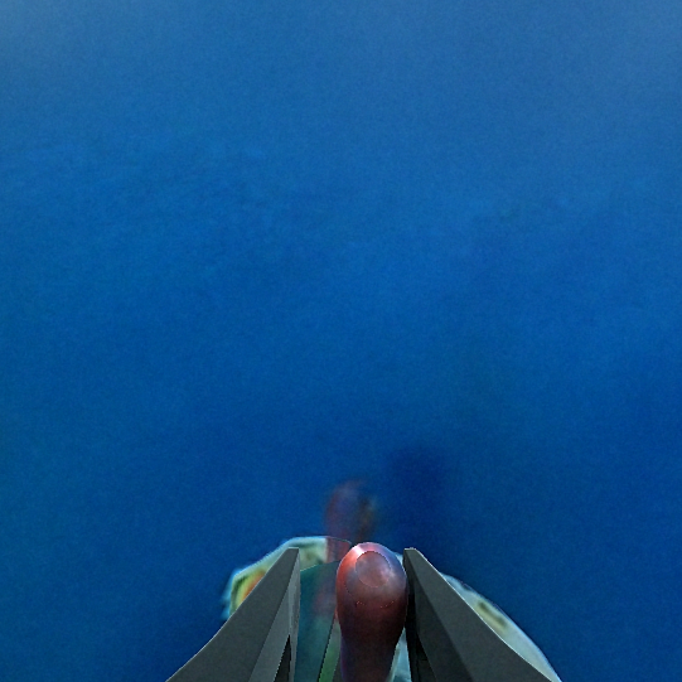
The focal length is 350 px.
| the spot at pixel x=507, y=557 ↔ the clamp lever at x=378, y=593 distance | 7.0 cm |
| dist the spot at pixel x=138, y=245 to the spot at pixel x=319, y=639 | 17.0 cm |
| the spot at pixel x=114, y=654 behind the spot at pixel x=507, y=557 (depth) | 3.4 cm |
| depth of the clamp lever at x=378, y=593 | 6.5 cm |
| the spot at pixel x=0, y=251 or the spot at pixel x=319, y=639 farther away | The spot at pixel x=0, y=251 |
| lens-to-spot at pixel x=427, y=346 distance | 12.3 cm |
